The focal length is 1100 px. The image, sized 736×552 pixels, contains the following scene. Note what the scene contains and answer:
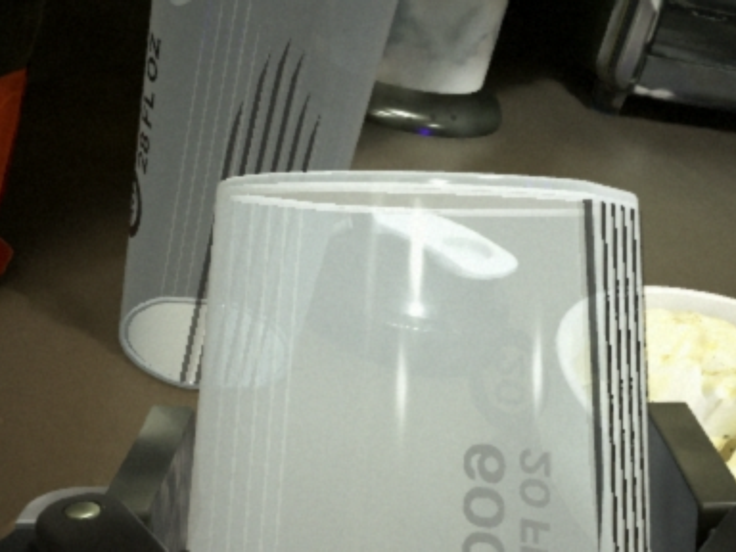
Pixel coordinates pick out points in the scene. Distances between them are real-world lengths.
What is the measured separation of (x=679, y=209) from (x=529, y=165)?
0.344ft

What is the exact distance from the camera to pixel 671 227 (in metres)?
0.705

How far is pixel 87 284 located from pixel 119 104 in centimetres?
22.4

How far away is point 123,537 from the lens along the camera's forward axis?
0.137m

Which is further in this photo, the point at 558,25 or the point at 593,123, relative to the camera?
the point at 558,25

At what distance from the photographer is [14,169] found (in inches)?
21.58

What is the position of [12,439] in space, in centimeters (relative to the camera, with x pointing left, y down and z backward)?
(11.7, 5.4, -36.7)

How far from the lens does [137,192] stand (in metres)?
0.397

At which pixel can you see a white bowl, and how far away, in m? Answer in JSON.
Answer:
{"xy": [673, 298], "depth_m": 0.432}

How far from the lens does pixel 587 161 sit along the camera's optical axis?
784 mm

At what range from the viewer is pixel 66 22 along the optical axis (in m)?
0.659

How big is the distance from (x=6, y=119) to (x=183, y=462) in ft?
0.869

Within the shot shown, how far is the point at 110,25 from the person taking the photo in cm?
69.6

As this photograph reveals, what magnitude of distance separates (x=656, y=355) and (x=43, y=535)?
0.311m

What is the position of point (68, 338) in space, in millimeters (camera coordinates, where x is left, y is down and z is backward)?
(116, 24, -427)

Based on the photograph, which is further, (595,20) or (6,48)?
(595,20)

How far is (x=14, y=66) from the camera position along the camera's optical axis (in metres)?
0.392

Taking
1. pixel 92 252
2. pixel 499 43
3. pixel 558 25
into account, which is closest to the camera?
pixel 92 252
